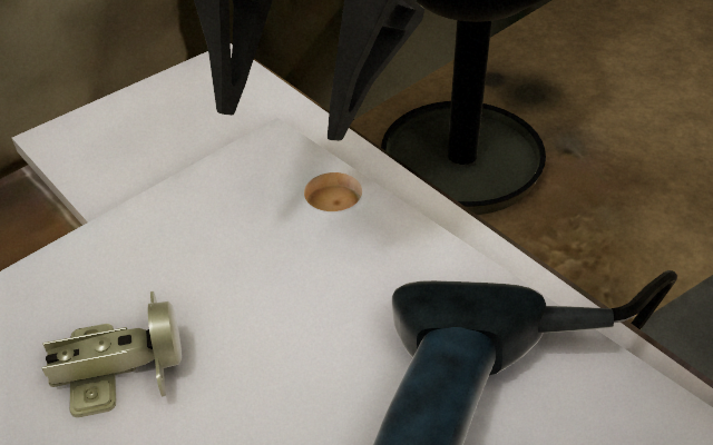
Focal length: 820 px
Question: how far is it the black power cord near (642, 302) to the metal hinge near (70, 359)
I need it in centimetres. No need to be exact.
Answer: 28 cm

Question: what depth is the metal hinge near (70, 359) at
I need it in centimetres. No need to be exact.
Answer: 39 cm

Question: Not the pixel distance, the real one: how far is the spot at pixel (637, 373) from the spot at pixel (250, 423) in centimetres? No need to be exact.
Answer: 19 cm

